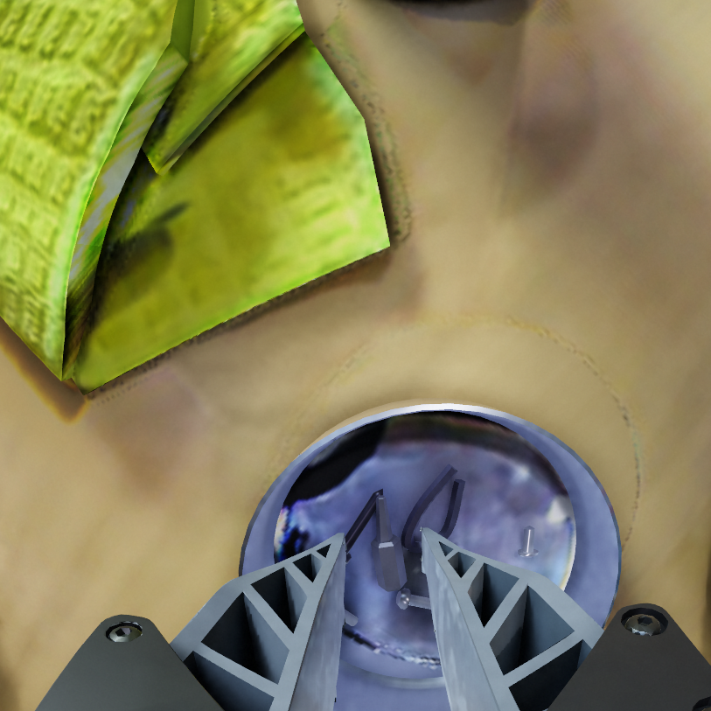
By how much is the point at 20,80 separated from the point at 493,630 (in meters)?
0.14

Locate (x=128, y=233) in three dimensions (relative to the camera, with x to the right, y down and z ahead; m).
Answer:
(-0.053, -0.029, 0.118)

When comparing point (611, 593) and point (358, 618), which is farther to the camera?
point (358, 618)

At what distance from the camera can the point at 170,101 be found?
10.7cm

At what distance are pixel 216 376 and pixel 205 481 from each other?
0.087 feet

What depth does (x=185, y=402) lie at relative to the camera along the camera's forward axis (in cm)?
12.7

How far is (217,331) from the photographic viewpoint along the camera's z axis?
4.89 inches

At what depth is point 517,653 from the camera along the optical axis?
7.5cm

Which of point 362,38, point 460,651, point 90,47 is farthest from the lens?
point 362,38

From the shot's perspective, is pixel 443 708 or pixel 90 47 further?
pixel 443 708

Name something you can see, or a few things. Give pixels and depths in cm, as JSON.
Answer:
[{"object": "yellow-green cloth", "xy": [49, 37], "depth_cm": 9.5}]

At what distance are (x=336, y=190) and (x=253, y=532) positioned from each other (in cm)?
7.5

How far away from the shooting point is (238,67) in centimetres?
10.5

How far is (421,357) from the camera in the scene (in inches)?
4.87

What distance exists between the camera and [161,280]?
0.12m

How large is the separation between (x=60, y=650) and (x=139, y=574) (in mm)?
48

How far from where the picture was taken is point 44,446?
0.13 metres

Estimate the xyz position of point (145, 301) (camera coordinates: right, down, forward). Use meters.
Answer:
(-0.048, -0.013, 0.119)
